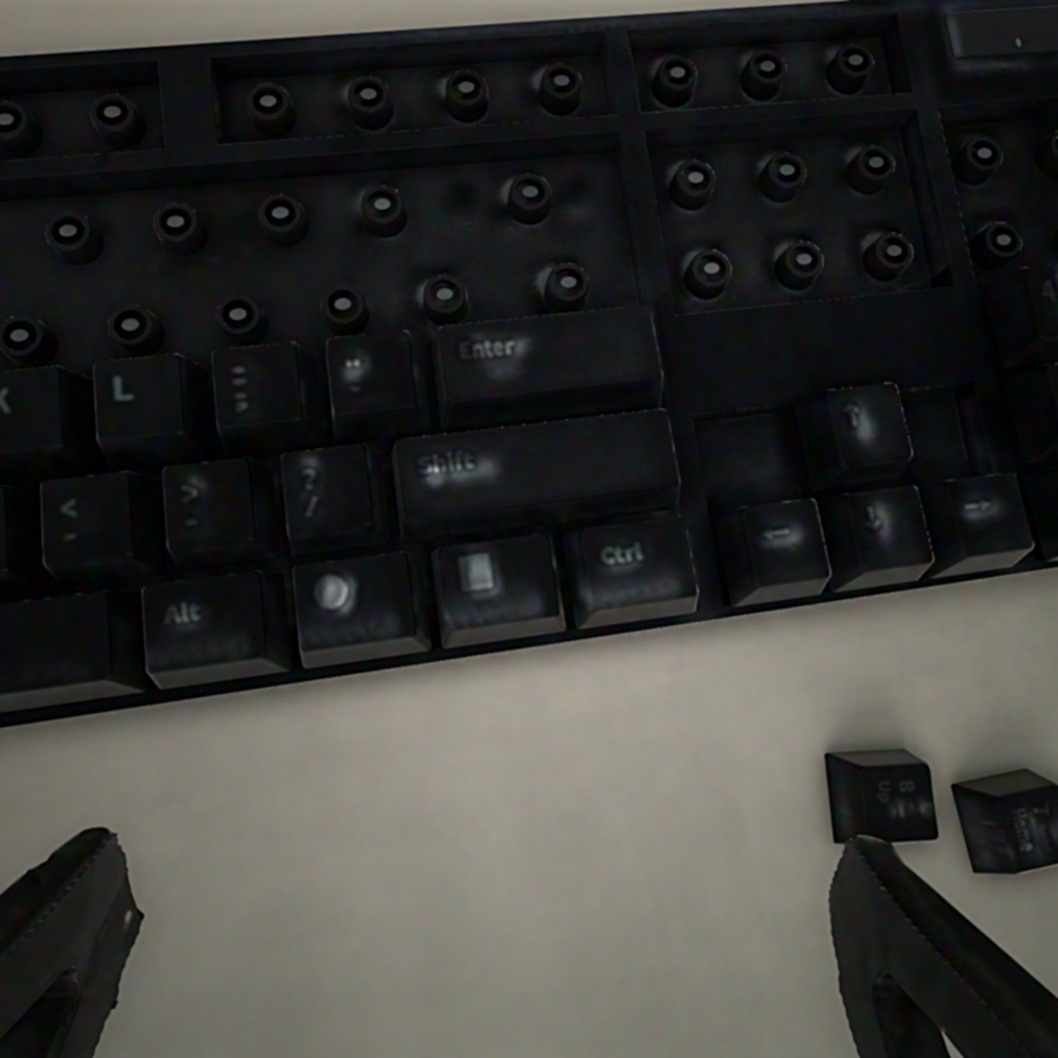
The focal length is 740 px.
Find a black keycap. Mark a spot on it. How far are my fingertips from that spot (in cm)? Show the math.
Where the fingertips would meet: at (489, 865), depth ≈ 9.5 cm
Black keycap: at (994, 805), depth ≈ 14.1 cm
Ahead = object depth - fingertip depth = 14.1 - 9.5 = 4.6 cm
Right of the fingertips ≈ 9.4 cm
Down from the fingertips ≈ 1.0 cm
Distance = √(ahead² + right² + down²) = √(4.6² + 9.4² + 1.0²) = 10.5 cm
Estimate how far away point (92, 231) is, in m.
0.138
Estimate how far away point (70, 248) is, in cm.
13.7
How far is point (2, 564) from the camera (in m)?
0.118
